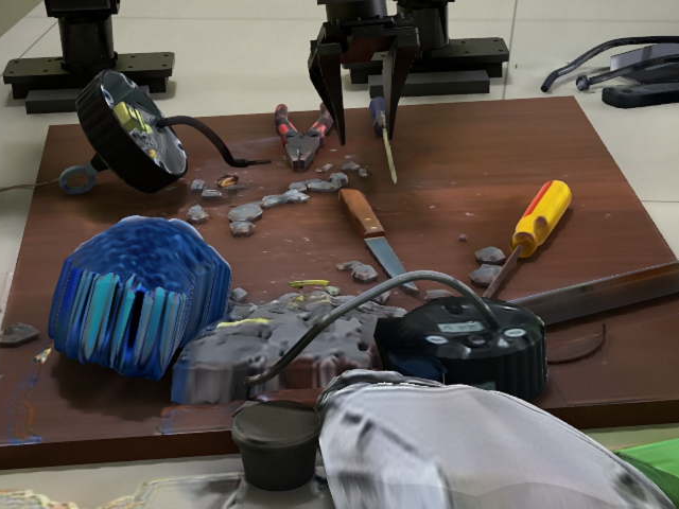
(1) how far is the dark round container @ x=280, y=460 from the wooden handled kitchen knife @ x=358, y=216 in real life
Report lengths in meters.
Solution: 0.42 meters.
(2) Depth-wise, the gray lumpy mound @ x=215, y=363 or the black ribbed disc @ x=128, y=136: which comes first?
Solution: The gray lumpy mound.
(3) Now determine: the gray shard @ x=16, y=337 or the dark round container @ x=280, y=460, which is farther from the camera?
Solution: The gray shard.
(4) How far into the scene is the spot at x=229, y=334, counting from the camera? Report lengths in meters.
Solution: 1.26 meters.
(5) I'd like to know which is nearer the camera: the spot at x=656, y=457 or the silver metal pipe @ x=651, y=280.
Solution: The spot at x=656, y=457.
